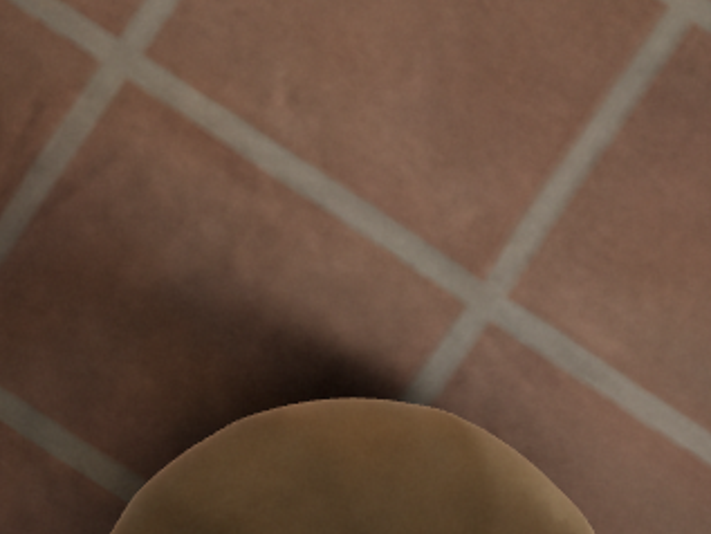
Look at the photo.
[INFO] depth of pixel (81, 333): 11.1 centimeters
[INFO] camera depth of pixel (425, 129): 11.3 centimeters
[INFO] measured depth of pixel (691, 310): 11.5 centimeters
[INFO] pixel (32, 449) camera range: 11.1 centimeters
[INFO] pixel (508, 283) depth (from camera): 11.2 centimeters
